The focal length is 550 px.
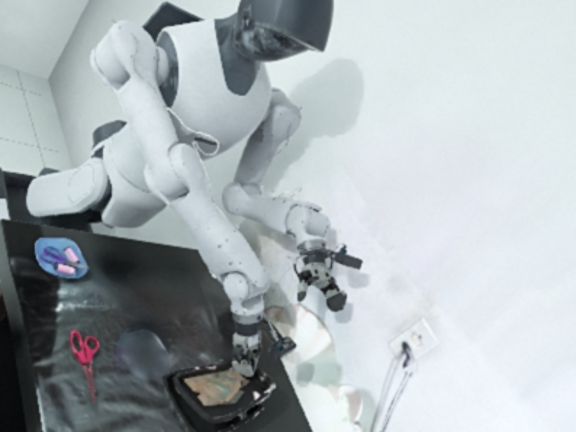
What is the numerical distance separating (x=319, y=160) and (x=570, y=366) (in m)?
0.88

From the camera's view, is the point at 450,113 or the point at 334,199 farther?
the point at 334,199

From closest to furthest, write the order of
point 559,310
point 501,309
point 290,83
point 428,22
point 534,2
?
point 559,310
point 501,309
point 534,2
point 428,22
point 290,83

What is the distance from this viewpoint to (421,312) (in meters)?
1.37

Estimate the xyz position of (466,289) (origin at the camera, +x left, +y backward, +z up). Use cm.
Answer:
(-41.9, -130.4, -17.4)

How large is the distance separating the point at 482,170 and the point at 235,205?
2.313ft

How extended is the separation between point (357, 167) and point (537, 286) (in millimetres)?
588

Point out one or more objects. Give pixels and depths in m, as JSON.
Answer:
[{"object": "blue dish", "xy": [57, 242], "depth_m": 1.360}, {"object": "black container", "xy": [187, 416], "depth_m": 1.268}, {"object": "red scissors", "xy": [87, 355], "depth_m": 1.193}]

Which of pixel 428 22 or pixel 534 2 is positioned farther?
pixel 428 22

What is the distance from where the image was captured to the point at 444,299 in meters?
1.34

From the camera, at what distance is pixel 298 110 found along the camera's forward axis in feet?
5.12

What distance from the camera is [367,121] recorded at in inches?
62.58

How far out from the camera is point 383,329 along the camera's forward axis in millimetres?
1432

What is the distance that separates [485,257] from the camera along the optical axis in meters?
1.29

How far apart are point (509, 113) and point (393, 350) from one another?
62.9 centimetres

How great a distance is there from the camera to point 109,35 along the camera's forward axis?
47.04 inches

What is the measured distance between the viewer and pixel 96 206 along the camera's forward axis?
1606mm

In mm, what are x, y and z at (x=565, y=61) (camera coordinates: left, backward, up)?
(-598, -1254, 331)
